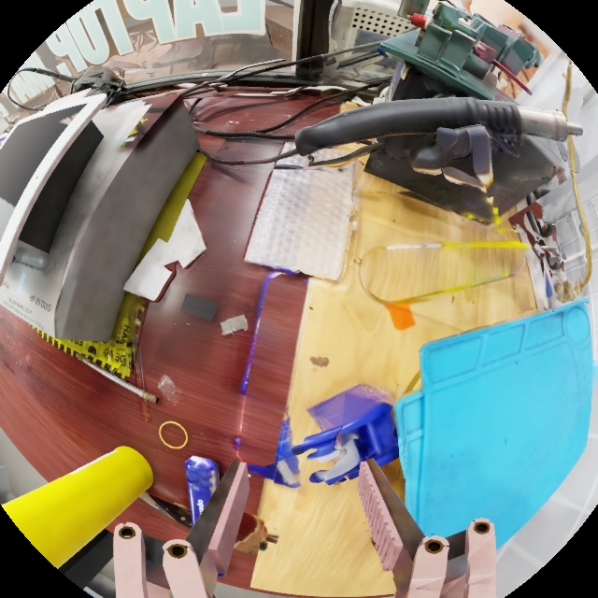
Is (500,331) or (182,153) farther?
(182,153)

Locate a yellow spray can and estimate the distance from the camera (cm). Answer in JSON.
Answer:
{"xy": [98, 479], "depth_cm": 13.4}

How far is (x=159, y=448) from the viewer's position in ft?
0.72

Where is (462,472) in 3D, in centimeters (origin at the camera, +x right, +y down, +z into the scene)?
(13.8, 14.7, 14.4)

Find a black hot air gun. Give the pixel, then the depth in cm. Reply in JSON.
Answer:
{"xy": [386, 115], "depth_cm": 14.2}

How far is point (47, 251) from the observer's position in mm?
151

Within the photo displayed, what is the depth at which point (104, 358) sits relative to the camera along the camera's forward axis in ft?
0.76

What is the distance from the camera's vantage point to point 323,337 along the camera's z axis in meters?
0.25

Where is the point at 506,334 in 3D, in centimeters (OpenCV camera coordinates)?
(18.6, 3.1, 16.8)

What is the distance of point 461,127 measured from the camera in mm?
119

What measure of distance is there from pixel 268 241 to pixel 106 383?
0.859ft

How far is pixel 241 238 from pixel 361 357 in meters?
0.18

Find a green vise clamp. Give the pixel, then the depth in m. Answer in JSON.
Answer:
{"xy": [424, 49], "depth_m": 0.105}

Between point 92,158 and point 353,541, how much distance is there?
21.26 inches

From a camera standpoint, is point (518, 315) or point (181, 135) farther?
point (518, 315)

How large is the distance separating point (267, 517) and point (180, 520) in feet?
0.39

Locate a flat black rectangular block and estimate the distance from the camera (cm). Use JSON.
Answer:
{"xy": [195, 306], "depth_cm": 25.0}

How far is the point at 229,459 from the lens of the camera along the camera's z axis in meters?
0.22

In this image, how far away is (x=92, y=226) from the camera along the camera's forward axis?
0.17 m

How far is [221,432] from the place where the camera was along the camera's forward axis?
0.23 meters

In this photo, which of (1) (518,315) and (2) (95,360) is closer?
(2) (95,360)
